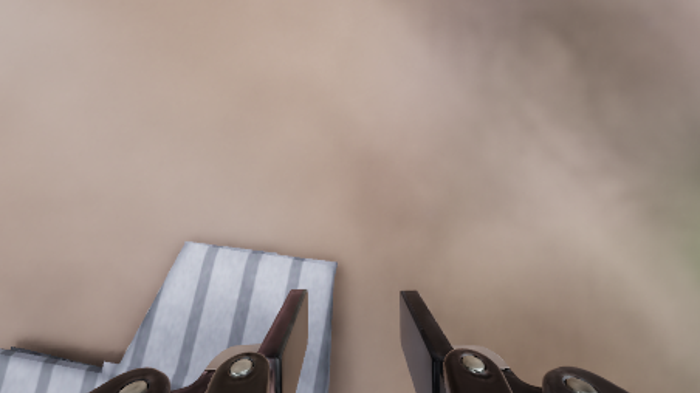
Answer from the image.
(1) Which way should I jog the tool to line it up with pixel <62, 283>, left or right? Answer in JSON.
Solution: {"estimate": "left"}
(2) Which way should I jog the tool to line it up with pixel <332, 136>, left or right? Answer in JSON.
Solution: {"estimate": "left"}
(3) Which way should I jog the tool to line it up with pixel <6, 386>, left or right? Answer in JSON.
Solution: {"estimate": "left"}
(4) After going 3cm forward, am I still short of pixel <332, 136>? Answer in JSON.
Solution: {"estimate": true}
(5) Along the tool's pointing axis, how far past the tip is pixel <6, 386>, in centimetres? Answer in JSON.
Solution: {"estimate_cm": 4.4}
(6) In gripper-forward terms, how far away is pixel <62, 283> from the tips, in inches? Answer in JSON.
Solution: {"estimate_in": 2.2}
